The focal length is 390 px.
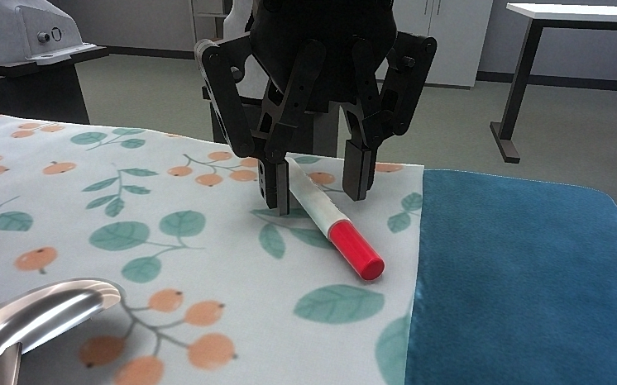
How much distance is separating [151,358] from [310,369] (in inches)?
2.65

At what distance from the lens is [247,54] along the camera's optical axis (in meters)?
0.194

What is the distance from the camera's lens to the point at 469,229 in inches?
10.01

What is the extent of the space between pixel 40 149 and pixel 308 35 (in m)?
0.291

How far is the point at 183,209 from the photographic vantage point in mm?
267

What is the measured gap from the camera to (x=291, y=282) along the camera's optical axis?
0.676 ft

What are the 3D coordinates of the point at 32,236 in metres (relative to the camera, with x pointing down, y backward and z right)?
(0.027, -0.237, -0.169)

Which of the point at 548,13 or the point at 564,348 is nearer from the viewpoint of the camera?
the point at 564,348

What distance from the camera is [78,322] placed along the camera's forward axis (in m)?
0.134

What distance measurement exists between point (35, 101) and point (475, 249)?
2.361 feet

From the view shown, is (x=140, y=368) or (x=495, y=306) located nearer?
(x=140, y=368)

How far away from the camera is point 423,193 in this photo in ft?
0.967

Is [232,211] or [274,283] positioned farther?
[232,211]

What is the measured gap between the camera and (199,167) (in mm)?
322

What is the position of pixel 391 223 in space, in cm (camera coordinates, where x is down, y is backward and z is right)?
(2.0, -25.6, 5.5)

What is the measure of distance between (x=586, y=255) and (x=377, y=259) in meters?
0.134

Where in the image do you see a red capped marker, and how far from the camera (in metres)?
(313, 207), 0.245 metres

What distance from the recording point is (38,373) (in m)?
0.157
